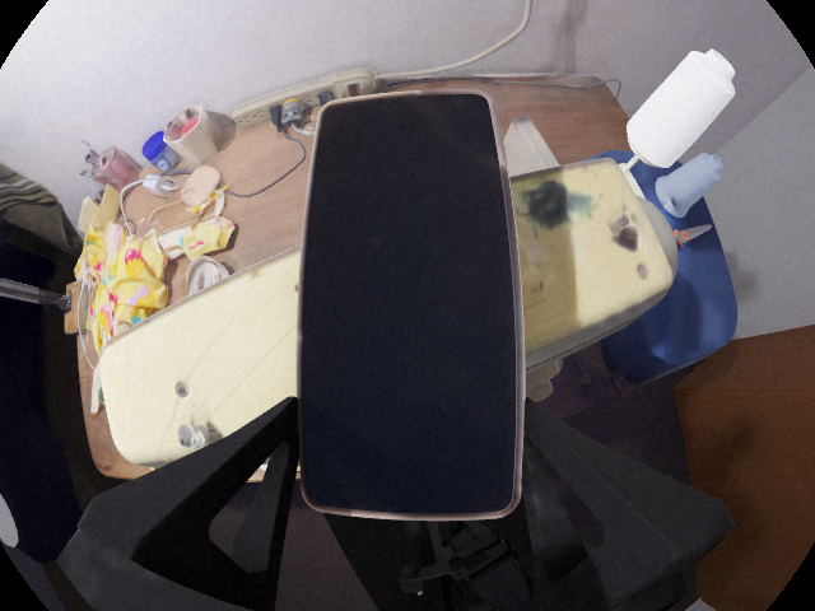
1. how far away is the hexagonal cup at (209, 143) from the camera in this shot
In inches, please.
17.3 inches
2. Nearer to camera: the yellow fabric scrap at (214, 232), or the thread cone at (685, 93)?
The thread cone
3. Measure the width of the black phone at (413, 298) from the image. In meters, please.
0.077 meters
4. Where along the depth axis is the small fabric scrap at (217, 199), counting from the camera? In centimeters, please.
45.2 centimeters
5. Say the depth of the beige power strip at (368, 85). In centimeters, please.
46.7 centimeters
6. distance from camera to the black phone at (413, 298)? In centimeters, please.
10.7 centimeters
